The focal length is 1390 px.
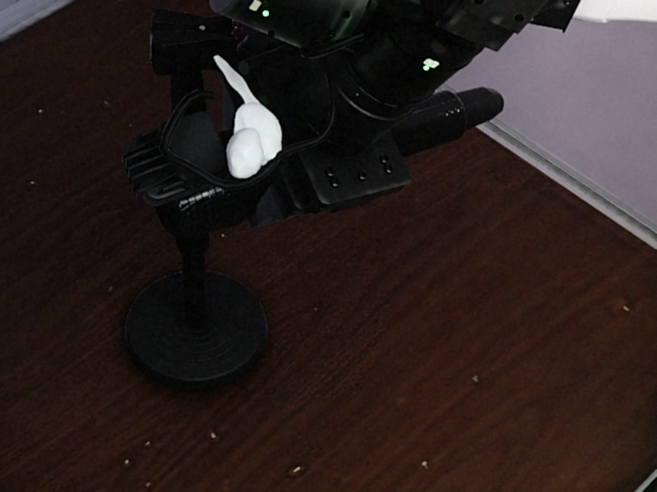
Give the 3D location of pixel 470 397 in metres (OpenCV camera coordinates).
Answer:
(0.109, 0.117, 1.068)

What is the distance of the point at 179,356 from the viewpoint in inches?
41.63

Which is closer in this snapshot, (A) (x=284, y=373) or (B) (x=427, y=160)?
(A) (x=284, y=373)

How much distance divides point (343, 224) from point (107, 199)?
7.96 inches

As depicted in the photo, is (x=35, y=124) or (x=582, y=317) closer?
(x=582, y=317)

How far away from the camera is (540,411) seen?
1.062m

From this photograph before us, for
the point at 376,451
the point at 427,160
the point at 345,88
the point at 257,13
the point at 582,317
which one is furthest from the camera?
the point at 427,160

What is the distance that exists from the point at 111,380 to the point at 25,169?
9.35 inches

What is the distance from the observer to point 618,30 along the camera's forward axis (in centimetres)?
115.8

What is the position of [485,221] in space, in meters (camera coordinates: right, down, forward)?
(0.134, -0.021, 1.185)

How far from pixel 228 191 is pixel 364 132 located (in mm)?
105

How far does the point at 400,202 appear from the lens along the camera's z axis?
3.919 ft

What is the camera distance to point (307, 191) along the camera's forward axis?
73.0 centimetres

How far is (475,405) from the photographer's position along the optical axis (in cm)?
106.3

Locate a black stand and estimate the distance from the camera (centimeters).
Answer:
[221, 335], 107.1 centimeters

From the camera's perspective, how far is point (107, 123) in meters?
1.238

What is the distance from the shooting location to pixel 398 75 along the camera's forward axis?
0.660 m

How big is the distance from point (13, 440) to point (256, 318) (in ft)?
0.675
